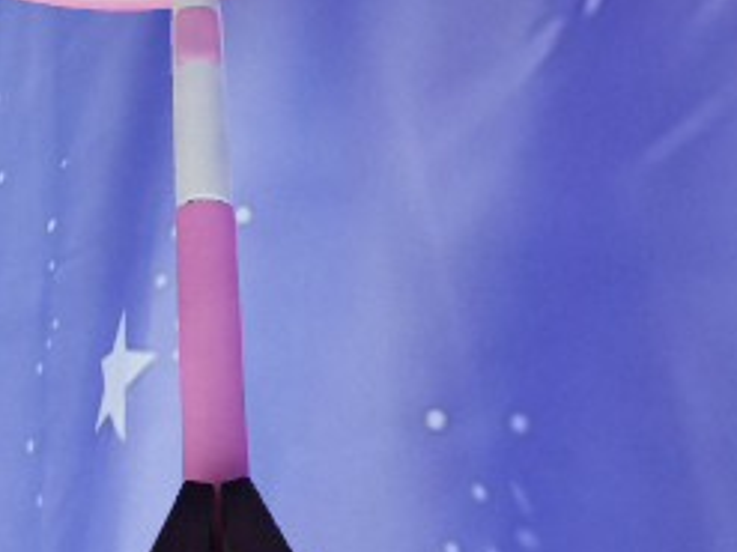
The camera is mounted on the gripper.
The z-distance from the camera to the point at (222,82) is 11 centimetres.
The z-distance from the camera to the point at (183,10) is 11 centimetres.
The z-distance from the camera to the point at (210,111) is 11 centimetres.
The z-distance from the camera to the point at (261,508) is 8 centimetres.
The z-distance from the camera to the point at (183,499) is 8 centimetres.
